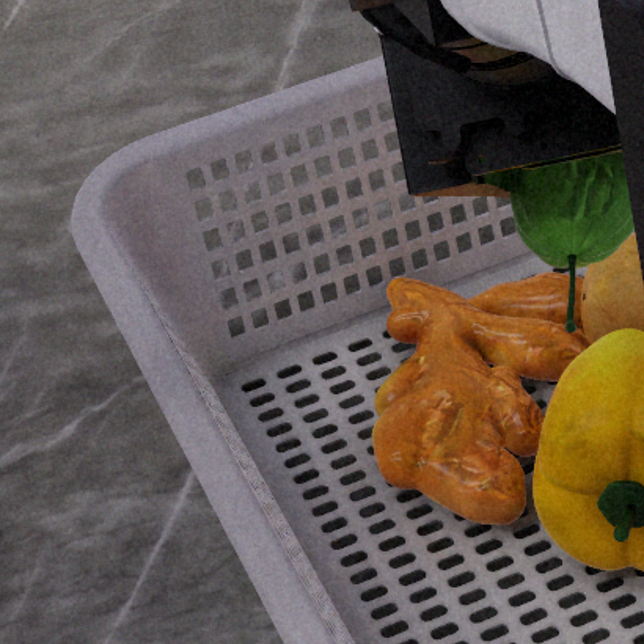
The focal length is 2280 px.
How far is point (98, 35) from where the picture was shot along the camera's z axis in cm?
113.6

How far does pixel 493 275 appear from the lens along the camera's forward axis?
0.968 m

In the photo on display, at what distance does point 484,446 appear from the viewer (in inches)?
34.11

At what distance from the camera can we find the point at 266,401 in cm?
94.0

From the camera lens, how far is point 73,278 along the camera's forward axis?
3.307 feet

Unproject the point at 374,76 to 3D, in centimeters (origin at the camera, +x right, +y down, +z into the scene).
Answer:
(2.1, -9.8, 91.4)

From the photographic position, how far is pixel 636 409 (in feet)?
2.635

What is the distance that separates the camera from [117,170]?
88.8cm

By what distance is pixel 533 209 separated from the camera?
74.8 cm

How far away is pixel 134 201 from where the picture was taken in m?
0.895

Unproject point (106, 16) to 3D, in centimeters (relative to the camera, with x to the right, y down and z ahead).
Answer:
(-10.7, -15.2, 114.7)

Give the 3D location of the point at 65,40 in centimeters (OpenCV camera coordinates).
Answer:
(-12.6, -13.9, 113.6)
